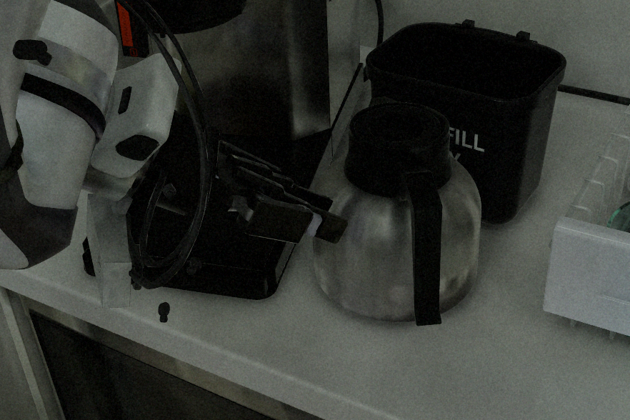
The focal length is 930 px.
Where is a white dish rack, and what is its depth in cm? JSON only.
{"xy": [595, 298], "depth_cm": 81.0}
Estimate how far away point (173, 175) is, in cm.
68.3
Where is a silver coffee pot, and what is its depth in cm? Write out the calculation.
Pixel: (402, 173)
Edges: (388, 322), (404, 102)
Span in the image = √((404 − 388)² + (322 − 102)²) = 221 px
True span ≈ 20.9 cm
Depth = focal length × true span ÷ span in the image = 930 × 20.9 ÷ 221 = 88.0 cm
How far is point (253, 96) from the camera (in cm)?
105.9
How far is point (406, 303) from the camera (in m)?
0.880
